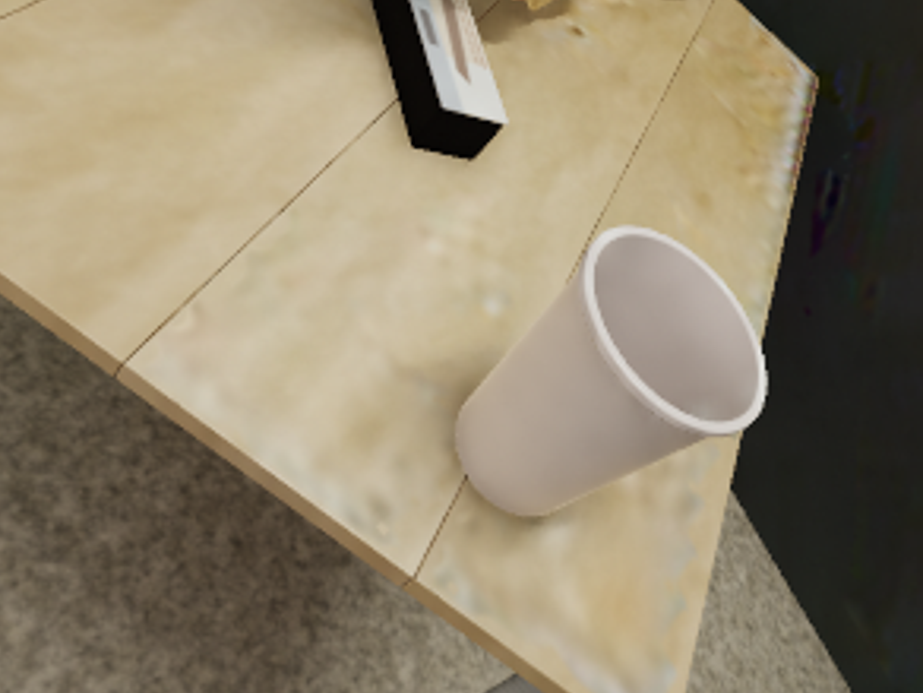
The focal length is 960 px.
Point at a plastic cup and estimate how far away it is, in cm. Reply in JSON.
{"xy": [599, 381], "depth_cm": 38.5}
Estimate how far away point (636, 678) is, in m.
0.461
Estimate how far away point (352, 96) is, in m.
0.567
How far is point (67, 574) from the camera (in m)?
0.756
